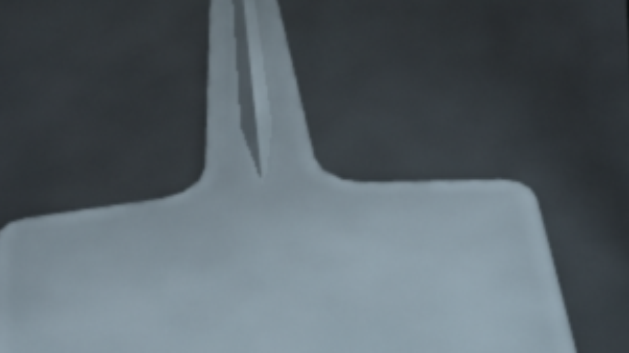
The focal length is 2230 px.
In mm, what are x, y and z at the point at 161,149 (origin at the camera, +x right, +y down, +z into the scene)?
(-19, -3, 272)

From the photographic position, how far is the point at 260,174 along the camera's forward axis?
0.264 meters

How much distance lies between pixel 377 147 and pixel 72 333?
0.156 ft

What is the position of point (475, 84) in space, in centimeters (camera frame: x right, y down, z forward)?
(2.0, -1.1, 27.9)

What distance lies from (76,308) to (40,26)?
0.058 metres

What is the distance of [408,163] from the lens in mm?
267

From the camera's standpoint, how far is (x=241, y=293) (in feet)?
0.814

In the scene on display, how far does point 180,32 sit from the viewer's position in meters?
0.290

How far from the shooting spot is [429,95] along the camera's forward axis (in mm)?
278

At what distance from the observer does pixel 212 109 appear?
275 mm

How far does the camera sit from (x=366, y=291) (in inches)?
9.75

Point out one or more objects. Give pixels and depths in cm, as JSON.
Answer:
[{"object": "tag", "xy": [235, 324], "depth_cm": 24.4}]

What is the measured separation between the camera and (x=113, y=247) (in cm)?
25.5

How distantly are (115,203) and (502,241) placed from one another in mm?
46
